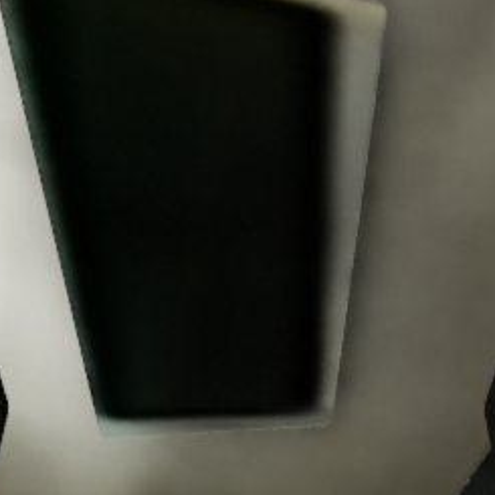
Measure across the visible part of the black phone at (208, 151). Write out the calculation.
Real size ≈ 8.0 cm
Endpoints: (36, 162), (369, 142)
Size in the image = sqrt((369 - 36)^2 + (162 - 142)^2) = 334 px
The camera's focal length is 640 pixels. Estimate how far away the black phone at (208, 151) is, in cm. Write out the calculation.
Distance from the camera = focal length * real size / size in the image = 640 * 8.0 / 334 = 15.3 cm
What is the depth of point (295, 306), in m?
0.174
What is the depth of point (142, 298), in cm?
17.4
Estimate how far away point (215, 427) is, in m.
0.200
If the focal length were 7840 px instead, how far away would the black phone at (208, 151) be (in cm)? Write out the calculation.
Distance from the camera = focal length * real size / size in the image = 7840 * 8.0 / 334 = 187.8 cm
